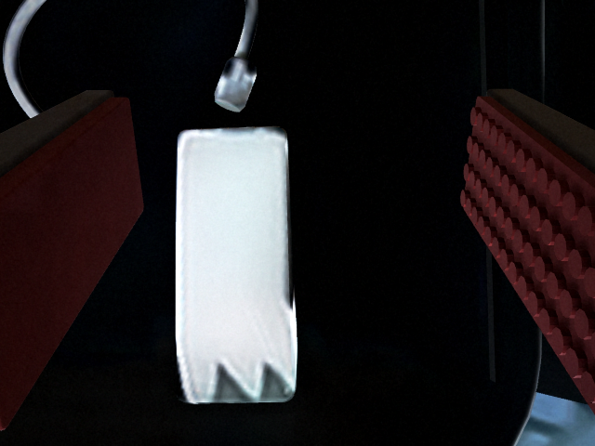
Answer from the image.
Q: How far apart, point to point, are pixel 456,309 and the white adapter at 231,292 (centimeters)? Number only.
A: 6.2
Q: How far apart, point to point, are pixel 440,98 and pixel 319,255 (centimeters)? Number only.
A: 5.9
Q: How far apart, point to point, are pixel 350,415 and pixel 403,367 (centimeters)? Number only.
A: 2.1
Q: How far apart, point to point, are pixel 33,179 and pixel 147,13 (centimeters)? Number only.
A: 13.3
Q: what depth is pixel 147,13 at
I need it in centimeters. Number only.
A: 18.0
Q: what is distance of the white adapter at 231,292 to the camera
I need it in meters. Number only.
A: 0.152
